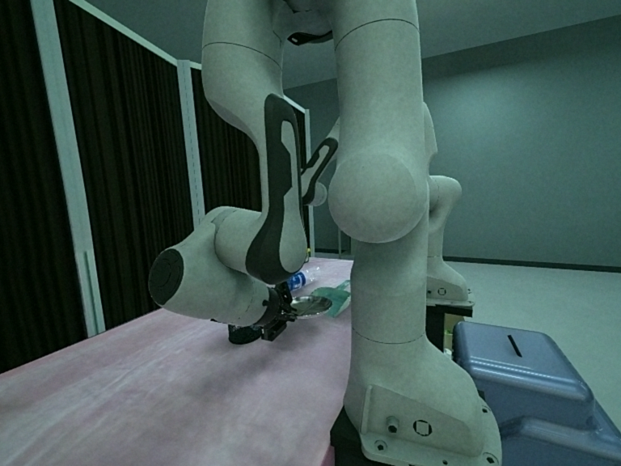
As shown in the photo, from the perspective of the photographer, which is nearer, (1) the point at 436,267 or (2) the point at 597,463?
(2) the point at 597,463

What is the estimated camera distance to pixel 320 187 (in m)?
0.95

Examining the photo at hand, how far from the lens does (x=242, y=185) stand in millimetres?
1504

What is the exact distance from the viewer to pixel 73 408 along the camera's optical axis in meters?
0.48

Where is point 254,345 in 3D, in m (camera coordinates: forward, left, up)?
(0.629, 0.129, -0.269)

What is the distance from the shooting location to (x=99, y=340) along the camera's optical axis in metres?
0.69

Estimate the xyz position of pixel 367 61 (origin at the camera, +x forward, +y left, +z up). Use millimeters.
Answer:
(287, -68, 197)

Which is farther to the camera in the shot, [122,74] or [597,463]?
[122,74]

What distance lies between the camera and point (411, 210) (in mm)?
239

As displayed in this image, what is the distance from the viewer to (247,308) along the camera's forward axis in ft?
1.38

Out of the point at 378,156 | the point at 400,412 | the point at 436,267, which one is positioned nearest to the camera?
the point at 378,156

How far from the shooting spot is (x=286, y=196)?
34.7 centimetres

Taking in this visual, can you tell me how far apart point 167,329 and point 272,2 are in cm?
77.0

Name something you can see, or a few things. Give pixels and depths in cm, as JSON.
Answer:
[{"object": "metal plate", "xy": [314, 310], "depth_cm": 66.7}]

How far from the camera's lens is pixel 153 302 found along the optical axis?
3.865 ft

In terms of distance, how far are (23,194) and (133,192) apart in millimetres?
291

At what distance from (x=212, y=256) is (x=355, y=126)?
263 mm

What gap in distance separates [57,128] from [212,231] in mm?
857
